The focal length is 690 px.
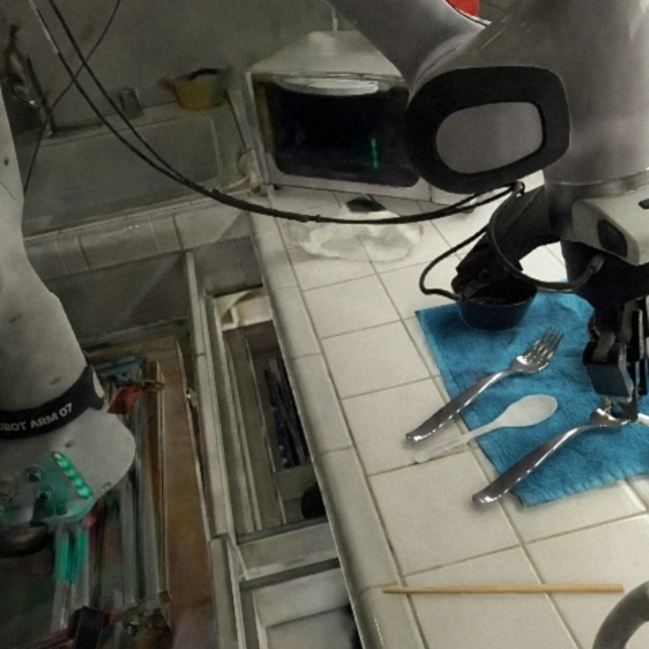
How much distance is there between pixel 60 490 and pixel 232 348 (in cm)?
38.4

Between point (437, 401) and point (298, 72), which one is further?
point (298, 72)

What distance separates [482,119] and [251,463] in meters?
0.584

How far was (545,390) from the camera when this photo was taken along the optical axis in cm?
69.8

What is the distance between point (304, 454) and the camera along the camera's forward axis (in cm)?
88.3

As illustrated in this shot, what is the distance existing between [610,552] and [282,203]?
75.5cm

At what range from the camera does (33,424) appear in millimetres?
717

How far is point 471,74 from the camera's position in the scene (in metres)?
0.458

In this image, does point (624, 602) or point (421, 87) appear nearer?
point (624, 602)

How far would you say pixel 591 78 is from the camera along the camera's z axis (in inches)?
17.50

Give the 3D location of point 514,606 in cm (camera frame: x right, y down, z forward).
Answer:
(14.4, 21.4, 52.2)

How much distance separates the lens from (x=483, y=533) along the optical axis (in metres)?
0.577

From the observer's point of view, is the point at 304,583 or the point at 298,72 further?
the point at 298,72

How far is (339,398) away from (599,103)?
394mm

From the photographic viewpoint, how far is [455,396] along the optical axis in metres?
0.712

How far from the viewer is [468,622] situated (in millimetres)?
516

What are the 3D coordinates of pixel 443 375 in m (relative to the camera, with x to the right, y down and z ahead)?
(0.126, 0.055, 0.735)

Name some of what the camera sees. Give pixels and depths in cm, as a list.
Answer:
- silver fork (490,494): 59.9 cm
- wooden chopstick (429,590): 53.7 cm
